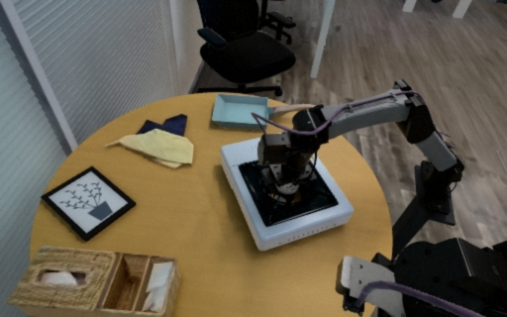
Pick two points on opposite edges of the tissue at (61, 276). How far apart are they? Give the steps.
Real span ≈ 7.5 cm
Edge pixels: (42, 275), (76, 278)
Apparent span = √((76 − 42)² + (278 − 275)²) = 34 px
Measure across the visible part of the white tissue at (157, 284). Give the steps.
Real span ≈ 11.1 cm
Edge pixels: (151, 310), (163, 262)
Apparent span = √((163 − 151)² + (310 − 262)²) = 49 px
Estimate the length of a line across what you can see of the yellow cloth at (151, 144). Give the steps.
Real span ≈ 25.0 cm
Edge pixels: (124, 136), (193, 156)
Apparent span = √((193 − 124)² + (156 − 136)²) = 72 px
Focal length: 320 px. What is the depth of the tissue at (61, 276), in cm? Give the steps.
Depth = focal length × real span ÷ apparent span = 320 × 7.5 ÷ 34 = 70.6 cm
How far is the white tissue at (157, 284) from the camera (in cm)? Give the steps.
Depth = focal length × real span ÷ apparent span = 320 × 11.1 ÷ 49 = 72.5 cm
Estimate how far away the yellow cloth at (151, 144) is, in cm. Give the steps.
Depth = focal length × real span ÷ apparent span = 320 × 25.0 ÷ 72 = 111.1 cm
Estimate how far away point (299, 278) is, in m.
0.801
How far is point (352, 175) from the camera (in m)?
1.045
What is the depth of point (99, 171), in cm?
99.2
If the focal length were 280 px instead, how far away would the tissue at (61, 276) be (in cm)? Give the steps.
Depth = focal length × real span ÷ apparent span = 280 × 7.5 ÷ 34 = 61.8 cm
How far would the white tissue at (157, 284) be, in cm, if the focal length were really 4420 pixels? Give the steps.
Depth = focal length × real span ÷ apparent span = 4420 × 11.1 ÷ 49 = 1001.3 cm
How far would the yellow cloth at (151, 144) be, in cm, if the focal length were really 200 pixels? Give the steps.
Depth = focal length × real span ÷ apparent span = 200 × 25.0 ÷ 72 = 69.4 cm
